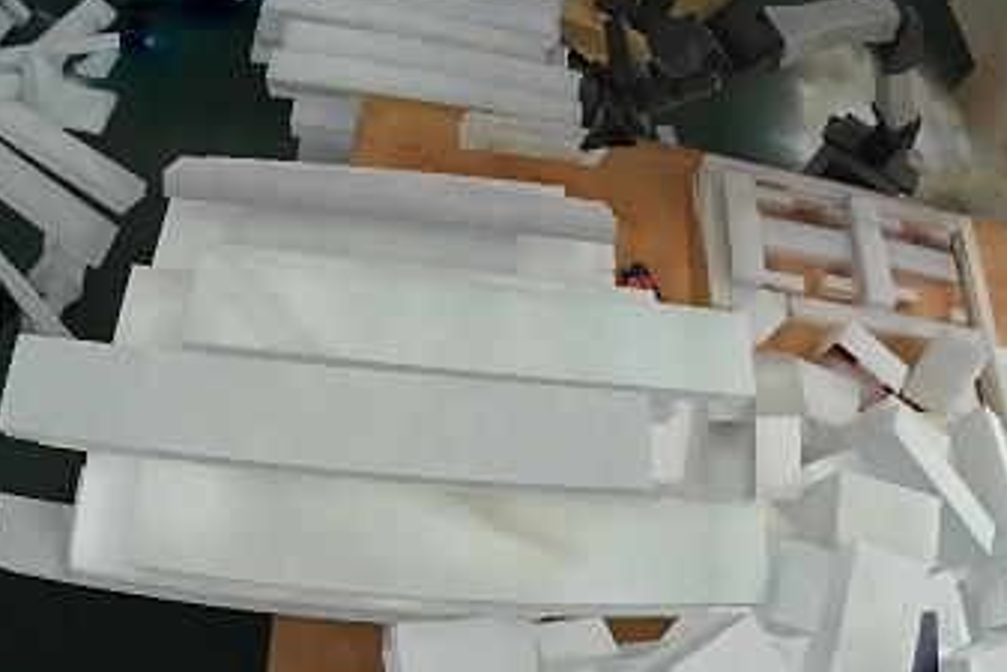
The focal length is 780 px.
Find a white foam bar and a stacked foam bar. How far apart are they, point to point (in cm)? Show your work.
White foam bar: pixel (557, 144), depth ≈ 101.6 cm
Stacked foam bar: pixel (255, 521), depth ≈ 51.8 cm
Difference in the image plane ≈ 44.1 cm
Depth difference = 101.6 − 51.8 = 49.8 cm
Distance = √(difference in the image plane² + depth difference²) = √(44.1² + 49.8²) = 66.5 cm
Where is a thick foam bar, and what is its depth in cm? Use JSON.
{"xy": [300, 37], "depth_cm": 112.9}
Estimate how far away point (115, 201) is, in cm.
132.7
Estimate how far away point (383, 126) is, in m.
1.096
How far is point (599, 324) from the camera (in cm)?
66.0
